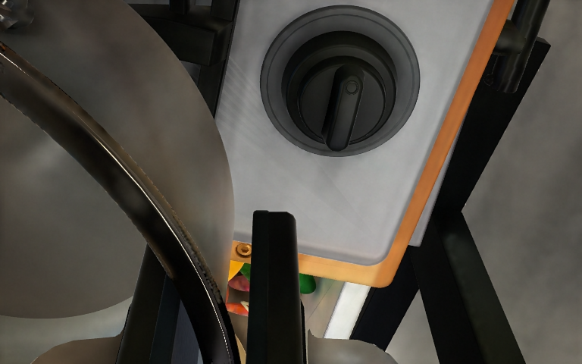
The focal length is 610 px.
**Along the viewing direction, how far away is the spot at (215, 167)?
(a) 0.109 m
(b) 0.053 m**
(a)

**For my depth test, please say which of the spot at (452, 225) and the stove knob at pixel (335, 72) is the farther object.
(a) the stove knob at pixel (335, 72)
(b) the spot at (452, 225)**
(b)

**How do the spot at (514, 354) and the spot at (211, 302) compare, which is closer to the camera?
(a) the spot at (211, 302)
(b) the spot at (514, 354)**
(a)

